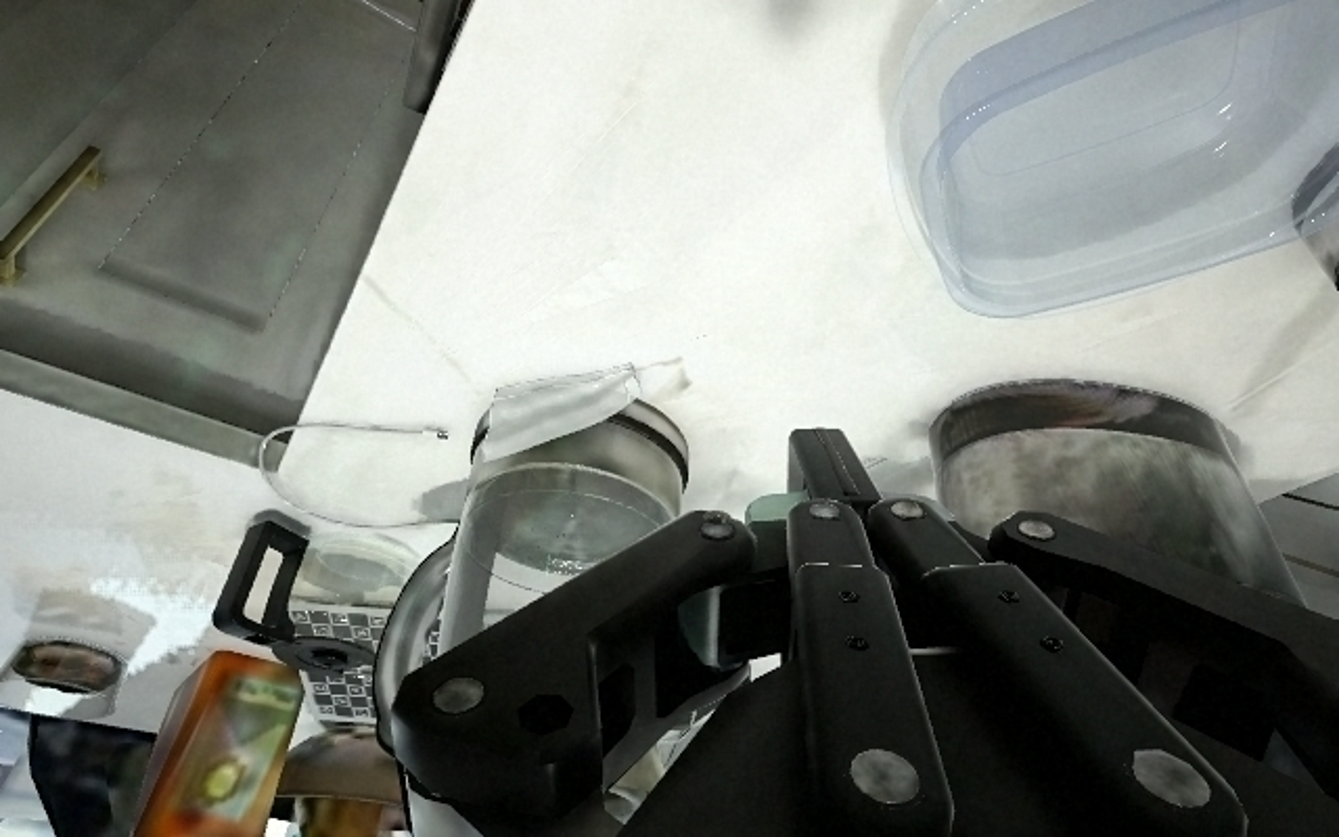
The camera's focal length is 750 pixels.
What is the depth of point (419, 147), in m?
0.36
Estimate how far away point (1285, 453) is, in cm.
52.1
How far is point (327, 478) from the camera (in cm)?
59.4
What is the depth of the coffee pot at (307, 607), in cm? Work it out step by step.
Real size ≈ 12.2 cm
Edge pixels: (284, 662), (340, 531)
Size in pixels = √((340 − 284)² + (662 − 531)²) = 142 px
Depth = focal length × real size / size in pixels = 750 × 12.2 / 142 = 64.4 cm
